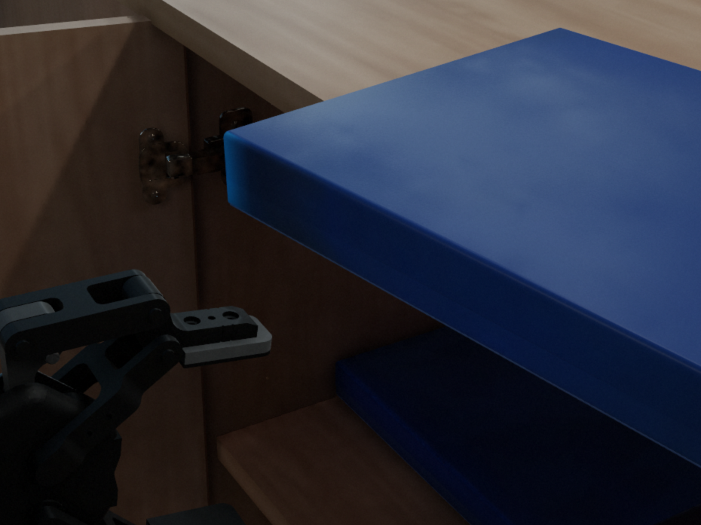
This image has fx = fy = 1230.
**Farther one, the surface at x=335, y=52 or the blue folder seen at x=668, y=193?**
The surface at x=335, y=52.

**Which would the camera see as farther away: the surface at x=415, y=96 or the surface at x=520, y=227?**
The surface at x=415, y=96.

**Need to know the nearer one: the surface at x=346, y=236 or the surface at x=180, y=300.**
The surface at x=346, y=236.

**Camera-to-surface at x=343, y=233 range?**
51 cm.

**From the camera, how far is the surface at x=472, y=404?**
108 cm.

